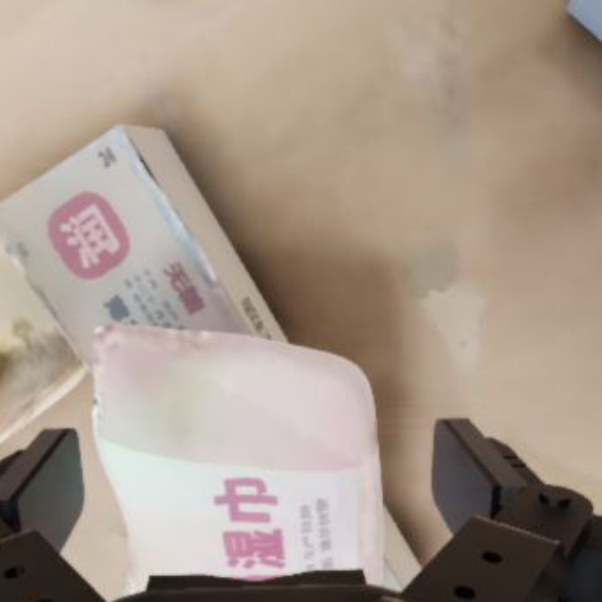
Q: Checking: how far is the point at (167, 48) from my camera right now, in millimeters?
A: 228 mm
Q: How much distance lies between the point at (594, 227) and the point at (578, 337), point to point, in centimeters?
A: 4.0 cm
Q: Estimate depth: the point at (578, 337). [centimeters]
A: 23.2 cm
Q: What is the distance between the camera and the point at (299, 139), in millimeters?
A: 229 mm
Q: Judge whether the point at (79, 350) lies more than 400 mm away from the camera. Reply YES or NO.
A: NO
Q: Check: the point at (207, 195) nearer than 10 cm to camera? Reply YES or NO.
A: NO
